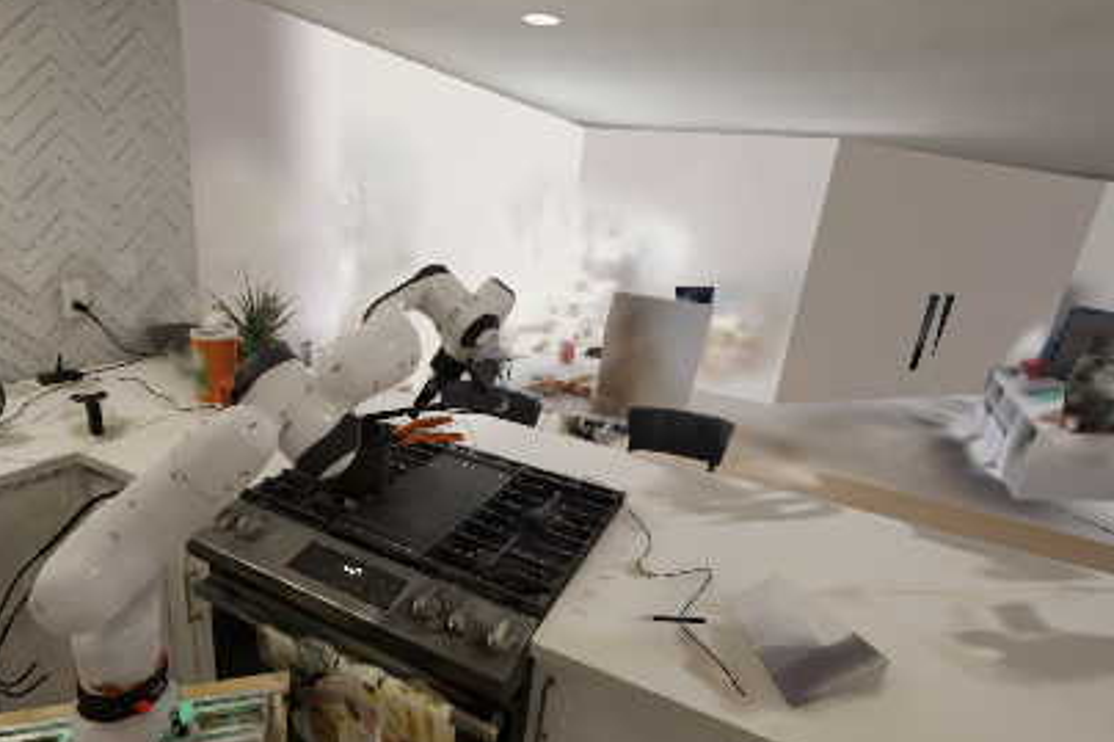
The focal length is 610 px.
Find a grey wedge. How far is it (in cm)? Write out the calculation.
Location: (776, 622)
Edge pixels: (774, 574), (846, 694)
Size in the image = √((846 − 774)² + (694 − 574)²) = 140 px
Physical size ≈ 26.3 cm
Distance from the camera = focal length × physical size / size in the image = 610 × 26.3 / 140 = 114.6 cm
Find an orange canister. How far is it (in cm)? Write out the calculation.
Location: (219, 362)
Edge pixels: (213, 325), (213, 402)
Size in the image = 402 − 325 = 77 px
Physical size ≈ 24.3 cm
Distance from the camera = focal length × physical size / size in the image = 610 × 24.3 / 77 = 192.5 cm
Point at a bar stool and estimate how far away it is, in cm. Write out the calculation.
Location: (643, 434)
Edge pixels: (628, 423), (727, 447)
Size in the image = √((727 − 628)² + (447 − 423)²) = 102 px
Physical size ≈ 31.0 cm
Distance from the camera = focal length × physical size / size in the image = 610 × 31.0 / 102 = 185.4 cm
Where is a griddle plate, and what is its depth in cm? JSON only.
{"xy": [409, 503], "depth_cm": 140.0}
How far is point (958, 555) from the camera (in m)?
1.452
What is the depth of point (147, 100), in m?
2.136
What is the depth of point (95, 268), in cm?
210.7
